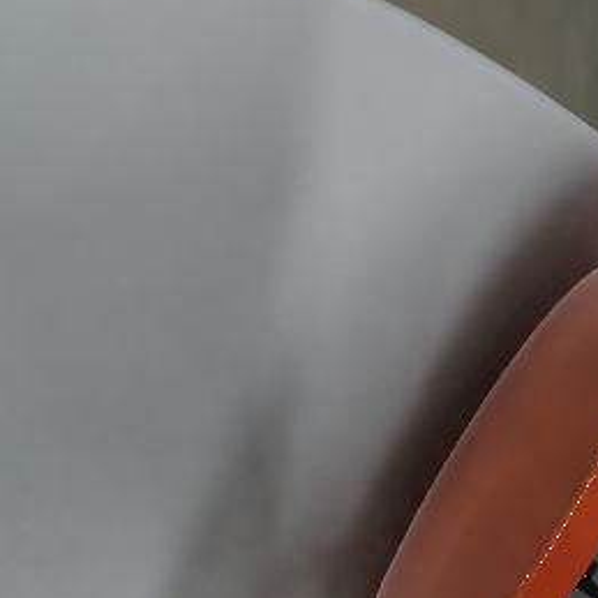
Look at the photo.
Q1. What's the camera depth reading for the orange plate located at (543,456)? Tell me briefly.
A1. Roughly 73 millimetres.

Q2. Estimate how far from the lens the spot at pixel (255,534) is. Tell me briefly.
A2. Roughly 75 millimetres.

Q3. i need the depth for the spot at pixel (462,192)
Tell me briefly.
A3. 80 millimetres.

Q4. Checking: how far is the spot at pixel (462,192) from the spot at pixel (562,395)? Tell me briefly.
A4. Around 36 millimetres, point to point.

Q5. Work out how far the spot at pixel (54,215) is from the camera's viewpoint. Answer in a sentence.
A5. I'd say 41 millimetres.

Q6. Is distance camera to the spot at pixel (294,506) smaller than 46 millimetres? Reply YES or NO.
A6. NO.

